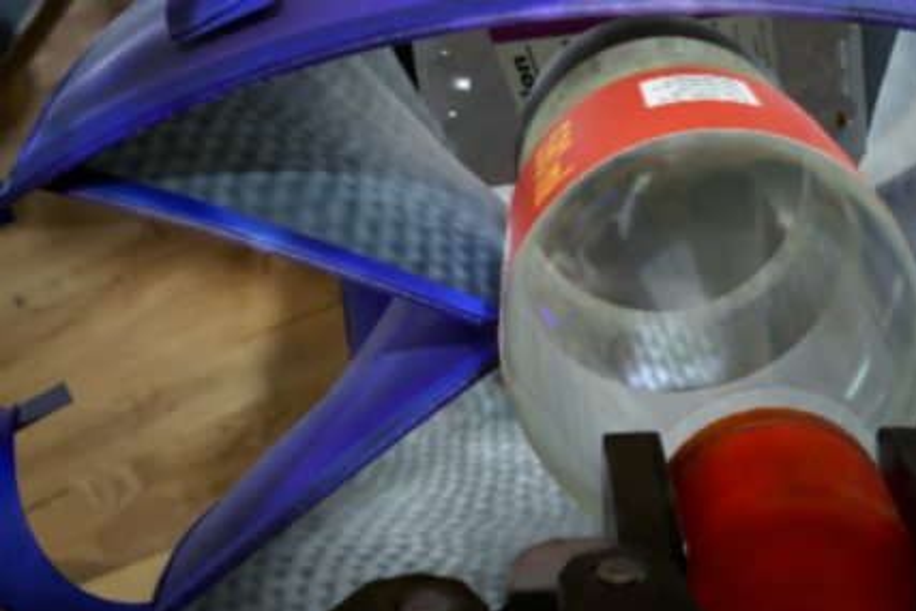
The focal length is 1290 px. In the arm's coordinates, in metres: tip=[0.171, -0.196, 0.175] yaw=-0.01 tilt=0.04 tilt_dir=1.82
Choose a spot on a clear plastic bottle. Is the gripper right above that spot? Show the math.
Clear plastic bottle: pixel (627, 290)
Where the gripper would land: (664, 263)
Offset right in the picture ≈ -0.017 m
Offset up in the picture ≈ 0.024 m (measured in the arm's xy plane; from this camera angle, the point appears below the landing spot)
Picture right, in the arm's axes = (cos(yaw), sin(yaw)) = (cos(-0.01), sin(-0.01)) = (1.000, -0.010)
Picture up, in the arm's axes = (-sin(yaw), cos(yaw)) = (0.010, 1.000)
Move = offset right × picture right + offset up × picture up = -0.017 × (1.000, -0.010) + 0.024 × (0.010, 1.000) = (-0.017, 0.024) m
New position = tip + move = (0.171, -0.196) + (-0.017, 0.024) = (0.154, -0.172) m
Distance to move = √((-0.017)² + 0.024²) = 0.029 m
Lined up (within 0.02 m)? 0.029 ≥ 0.02, so no
